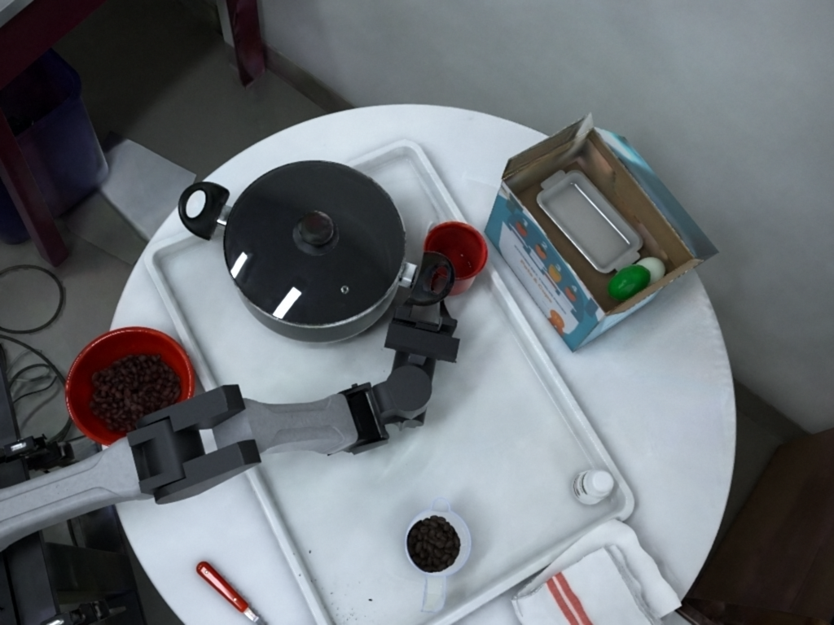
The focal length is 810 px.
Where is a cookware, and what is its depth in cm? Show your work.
Location: (326, 264)
Endpoints: (223, 244), (406, 244)
Apparent size = 406 - 223 = 183 px
True size: about 24.4 cm
Distance = focal length * true size / apparent size = 810 * 24.4 / 183 = 108.0 cm
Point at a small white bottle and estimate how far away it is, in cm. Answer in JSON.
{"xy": [585, 482], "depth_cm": 107.8}
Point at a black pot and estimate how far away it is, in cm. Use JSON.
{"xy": [287, 333], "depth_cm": 109.5}
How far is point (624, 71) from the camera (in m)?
1.377
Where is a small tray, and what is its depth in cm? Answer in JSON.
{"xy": [570, 199], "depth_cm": 118.4}
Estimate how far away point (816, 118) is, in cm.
120.5
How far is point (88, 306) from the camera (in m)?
1.917
